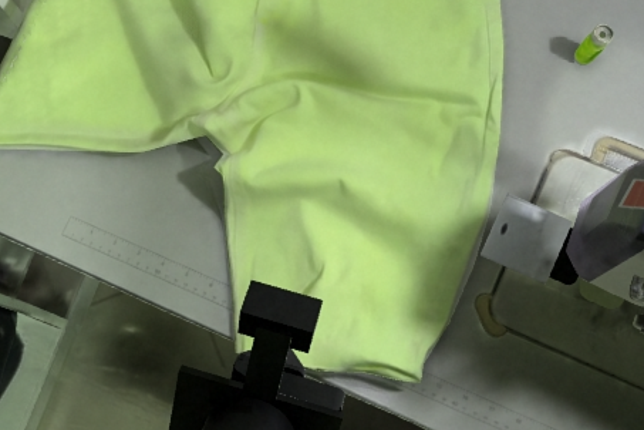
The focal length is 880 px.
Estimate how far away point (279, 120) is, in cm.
82.8
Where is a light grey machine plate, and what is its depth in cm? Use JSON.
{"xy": [529, 242], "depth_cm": 81.3}
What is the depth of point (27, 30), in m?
0.884
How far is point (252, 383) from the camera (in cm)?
50.5
